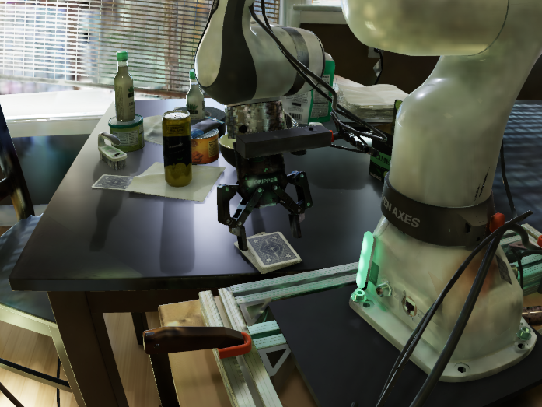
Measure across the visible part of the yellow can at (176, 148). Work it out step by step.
Real size: about 15.2 cm
Opposite edges: (175, 109), (178, 187)
Apparent size = sqrt((178 - 175)^2 + (187 - 109)^2) = 78 px
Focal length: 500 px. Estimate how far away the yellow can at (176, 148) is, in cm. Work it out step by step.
Distance from the camera = focal length * real size / apparent size = 500 * 15.2 / 78 = 97.4 cm
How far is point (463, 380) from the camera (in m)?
0.443
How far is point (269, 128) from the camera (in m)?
0.719
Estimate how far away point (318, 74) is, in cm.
67.1
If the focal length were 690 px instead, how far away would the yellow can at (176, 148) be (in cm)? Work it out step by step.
Distance from the camera = focal length * real size / apparent size = 690 * 15.2 / 78 = 134.5 cm
